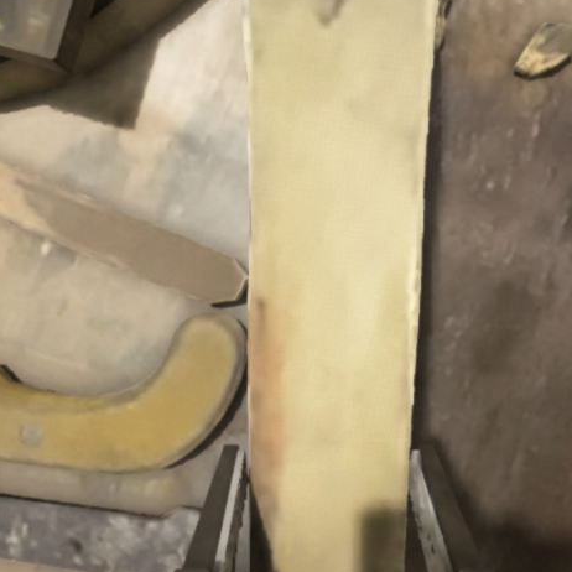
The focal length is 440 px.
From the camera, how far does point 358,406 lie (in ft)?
0.418

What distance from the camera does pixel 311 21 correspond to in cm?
12.7

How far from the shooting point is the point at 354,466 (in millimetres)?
128

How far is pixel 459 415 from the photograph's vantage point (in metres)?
0.235

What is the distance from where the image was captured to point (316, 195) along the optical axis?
12.7cm

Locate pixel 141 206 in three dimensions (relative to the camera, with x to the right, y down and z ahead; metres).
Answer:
(-0.078, -0.044, 0.243)

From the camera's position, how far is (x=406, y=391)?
12.7 cm

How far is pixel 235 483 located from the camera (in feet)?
0.401

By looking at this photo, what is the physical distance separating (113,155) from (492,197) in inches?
8.19

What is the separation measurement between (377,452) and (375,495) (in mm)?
13

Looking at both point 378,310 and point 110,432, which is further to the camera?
point 110,432

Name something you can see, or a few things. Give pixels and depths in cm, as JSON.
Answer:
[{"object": "wood chunk", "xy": [557, 41], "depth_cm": 21.7}, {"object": "pale wooden board", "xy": [360, 50], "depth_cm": 12.6}, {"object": "yellow handled pruning saw", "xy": [164, 401], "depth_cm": 22.4}]

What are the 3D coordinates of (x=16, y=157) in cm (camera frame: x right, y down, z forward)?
(-14.5, -7.0, 24.6)

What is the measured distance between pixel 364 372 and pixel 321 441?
0.024m

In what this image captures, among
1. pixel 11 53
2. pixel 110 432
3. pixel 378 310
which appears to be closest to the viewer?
pixel 378 310

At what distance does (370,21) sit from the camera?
0.413ft

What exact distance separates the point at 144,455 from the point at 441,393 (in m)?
0.159

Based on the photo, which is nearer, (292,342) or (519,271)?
(292,342)
